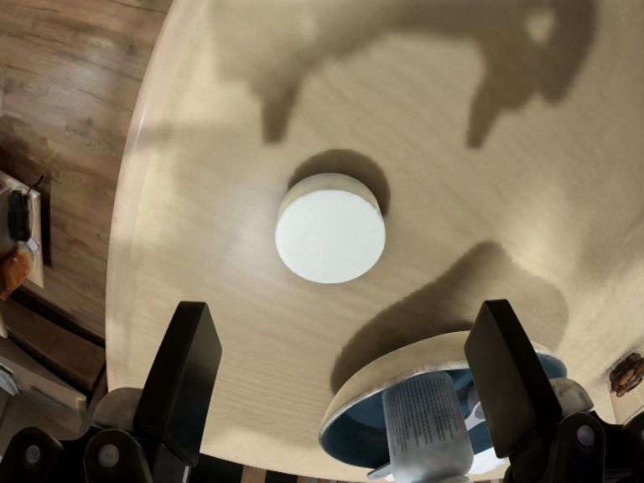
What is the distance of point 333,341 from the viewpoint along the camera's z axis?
7.20 inches

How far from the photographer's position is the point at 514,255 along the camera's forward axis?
15.0 cm

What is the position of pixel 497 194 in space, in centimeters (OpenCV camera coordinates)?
(8.1, -2.1, 13.2)

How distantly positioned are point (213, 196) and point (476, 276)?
5.40 inches

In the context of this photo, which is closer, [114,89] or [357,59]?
[357,59]

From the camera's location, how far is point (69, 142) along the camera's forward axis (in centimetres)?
83.6

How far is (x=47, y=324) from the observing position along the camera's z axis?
1.211m

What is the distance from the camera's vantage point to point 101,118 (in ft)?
2.646

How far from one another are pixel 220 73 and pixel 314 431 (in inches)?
10.99

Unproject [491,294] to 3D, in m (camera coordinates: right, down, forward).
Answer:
(0.097, 0.031, 0.165)

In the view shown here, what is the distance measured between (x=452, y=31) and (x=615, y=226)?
0.512ft

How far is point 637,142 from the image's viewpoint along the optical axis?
11.1 centimetres

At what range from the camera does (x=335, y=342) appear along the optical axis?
0.183 metres

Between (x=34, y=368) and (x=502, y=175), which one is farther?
(x=34, y=368)

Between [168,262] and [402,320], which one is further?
[402,320]

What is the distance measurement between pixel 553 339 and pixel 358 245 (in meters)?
0.190

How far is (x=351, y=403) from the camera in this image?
154 millimetres
